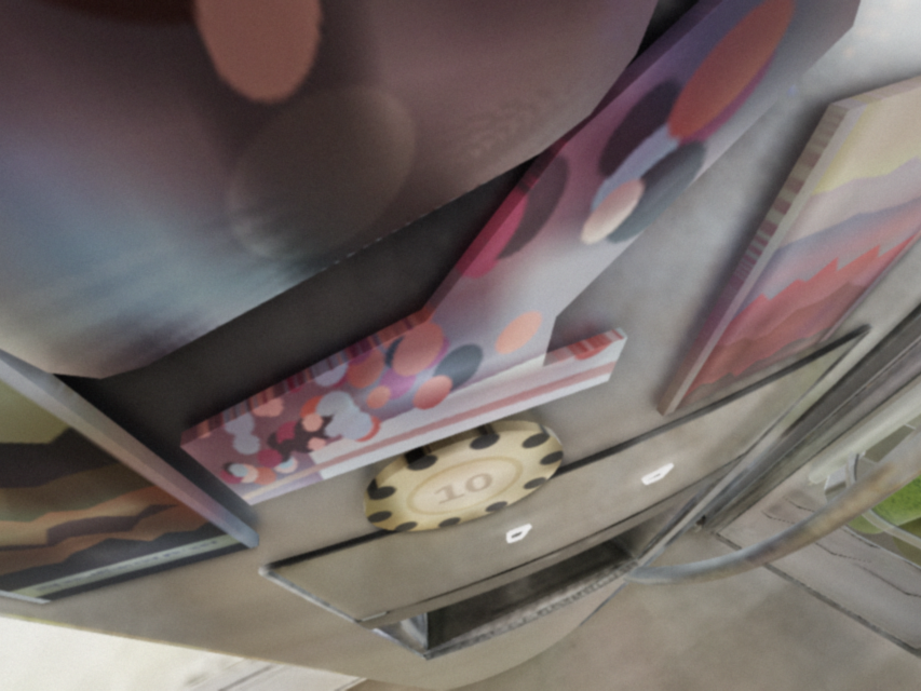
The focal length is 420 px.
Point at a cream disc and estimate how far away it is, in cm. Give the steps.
Location: (406, 495)
Edge pixels: (365, 511), (560, 443)
Apparent size = sqrt((560 - 365)^2 + (511 - 443)^2) = 207 px
Physical size ≈ 5.8 cm
Depth = focal length * physical size / apparent size = 420 * 5.8 / 207 = 11.8 cm
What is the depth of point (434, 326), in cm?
7.2
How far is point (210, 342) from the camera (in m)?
0.065
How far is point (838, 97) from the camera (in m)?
0.068
